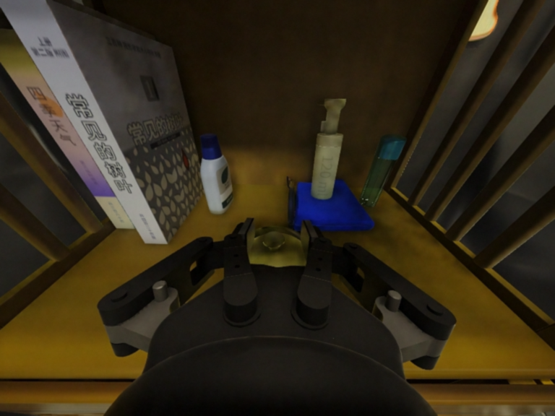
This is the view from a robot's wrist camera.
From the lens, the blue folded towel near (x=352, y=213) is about 0.296 m away.
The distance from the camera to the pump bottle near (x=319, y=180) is 0.333 m.
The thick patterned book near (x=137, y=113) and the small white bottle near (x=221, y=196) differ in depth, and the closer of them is the thick patterned book.
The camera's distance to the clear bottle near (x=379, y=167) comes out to 0.307 m.
